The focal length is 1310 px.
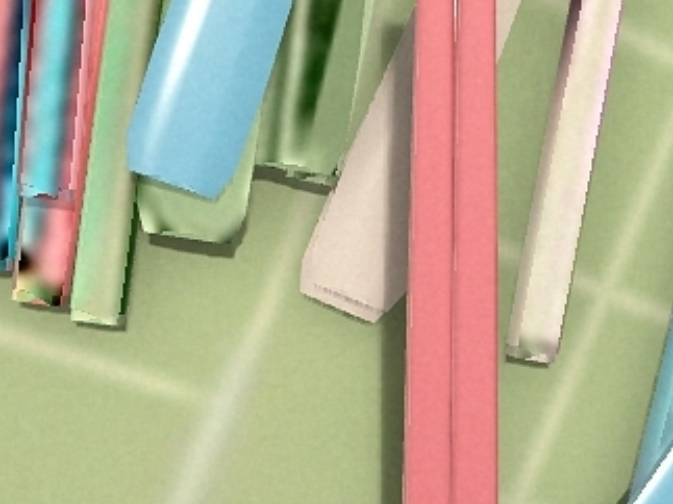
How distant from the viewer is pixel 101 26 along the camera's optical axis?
155 mm

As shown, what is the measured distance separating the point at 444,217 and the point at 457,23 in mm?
18

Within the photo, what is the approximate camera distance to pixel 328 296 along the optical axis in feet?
0.534

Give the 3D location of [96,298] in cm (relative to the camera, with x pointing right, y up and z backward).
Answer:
(-2.8, -0.6, -15.6)

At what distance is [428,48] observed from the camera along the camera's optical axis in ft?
0.409

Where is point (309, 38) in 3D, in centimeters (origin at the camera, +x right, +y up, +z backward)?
(-0.3, 2.5, -15.6)

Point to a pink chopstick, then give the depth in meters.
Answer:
[480, 90], 0.125 meters

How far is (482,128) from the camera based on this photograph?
4.95 inches

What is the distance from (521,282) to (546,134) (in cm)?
1.9

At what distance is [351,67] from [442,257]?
0.036m

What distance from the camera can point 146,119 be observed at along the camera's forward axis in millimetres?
149

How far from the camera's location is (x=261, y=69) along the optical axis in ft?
0.495

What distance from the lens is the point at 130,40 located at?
0.155 meters

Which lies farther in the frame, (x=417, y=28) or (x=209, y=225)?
(x=209, y=225)

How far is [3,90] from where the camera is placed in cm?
15.3
